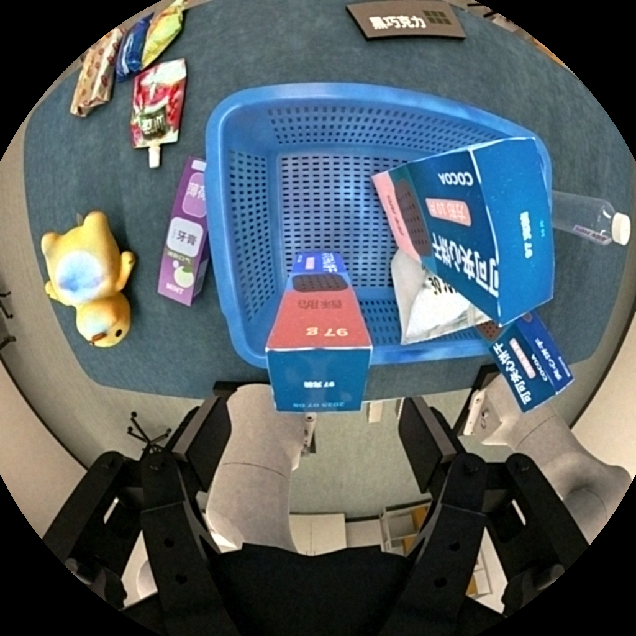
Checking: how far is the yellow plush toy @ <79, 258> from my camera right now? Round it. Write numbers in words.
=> Twenty centimetres
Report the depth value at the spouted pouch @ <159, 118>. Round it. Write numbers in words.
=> Nineteen centimetres
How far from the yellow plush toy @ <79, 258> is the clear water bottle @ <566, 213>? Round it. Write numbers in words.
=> Sixty-three centimetres
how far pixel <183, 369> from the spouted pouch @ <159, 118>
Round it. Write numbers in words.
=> Forty-one centimetres
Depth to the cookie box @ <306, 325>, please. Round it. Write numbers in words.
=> Fourteen centimetres
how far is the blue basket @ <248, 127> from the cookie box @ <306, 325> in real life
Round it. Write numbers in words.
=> Nineteen centimetres
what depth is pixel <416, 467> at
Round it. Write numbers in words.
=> Eight centimetres
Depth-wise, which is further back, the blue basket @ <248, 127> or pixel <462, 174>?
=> The blue basket @ <248, 127>
